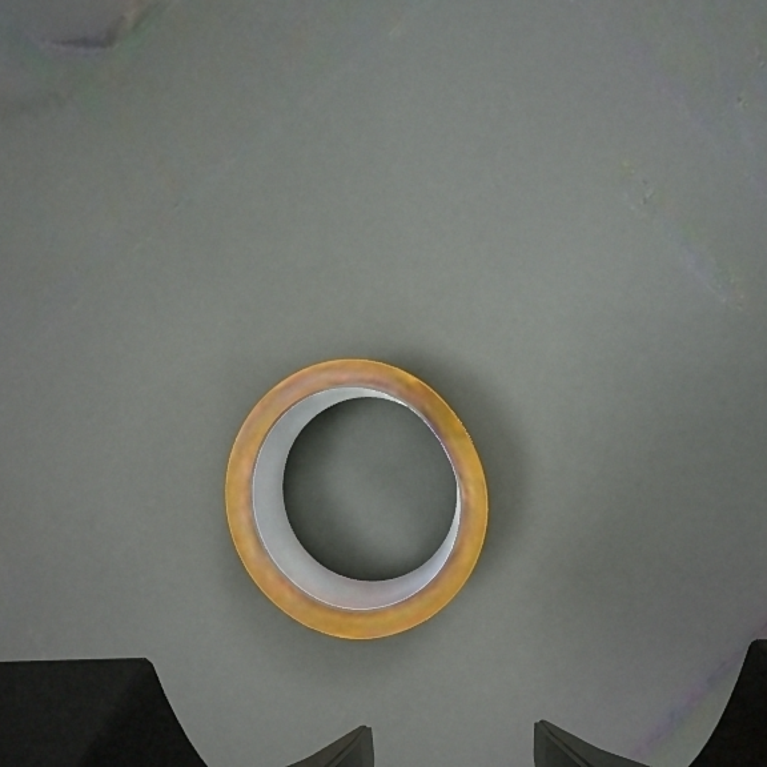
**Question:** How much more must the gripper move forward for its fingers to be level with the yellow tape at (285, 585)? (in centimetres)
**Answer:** 6.8 centimetres.

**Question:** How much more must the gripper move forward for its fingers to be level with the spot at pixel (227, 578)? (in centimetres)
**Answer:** 10.3 centimetres.

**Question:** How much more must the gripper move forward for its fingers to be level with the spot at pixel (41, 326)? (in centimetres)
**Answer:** 15.1 centimetres.

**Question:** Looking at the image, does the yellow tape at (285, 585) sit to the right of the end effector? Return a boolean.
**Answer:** False

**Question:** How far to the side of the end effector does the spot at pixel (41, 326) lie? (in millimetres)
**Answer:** 175 millimetres left.

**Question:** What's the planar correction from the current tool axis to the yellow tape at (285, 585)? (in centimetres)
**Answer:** 5.6 centimetres left, 1.1 centimetres down.

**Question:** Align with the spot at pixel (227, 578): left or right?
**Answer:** Left.

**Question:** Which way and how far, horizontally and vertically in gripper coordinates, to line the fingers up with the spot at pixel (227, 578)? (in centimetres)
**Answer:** 9.1 centimetres left, 3.5 centimetres down.

